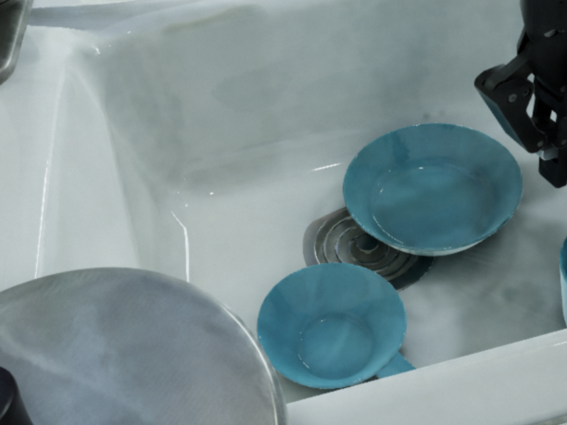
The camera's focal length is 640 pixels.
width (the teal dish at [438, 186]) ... 14 cm
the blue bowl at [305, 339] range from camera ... 46 cm
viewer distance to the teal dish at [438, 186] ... 56 cm
